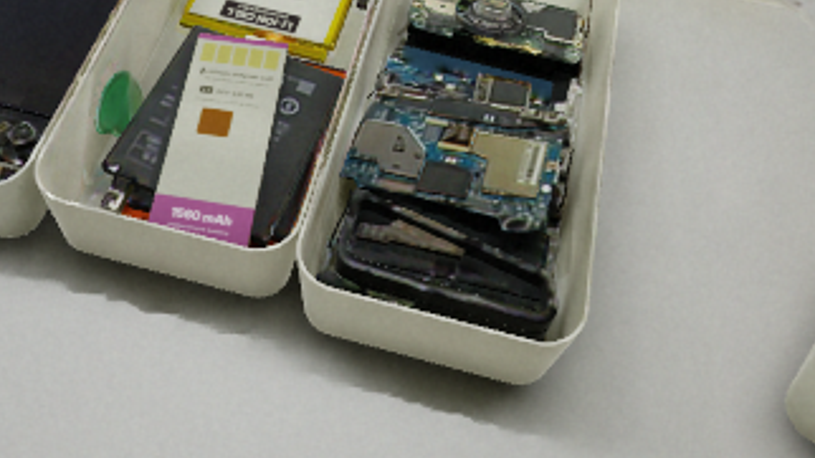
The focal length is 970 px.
> real length of the blue circuit board seen at (492, 140)?
0.072 m end to end.
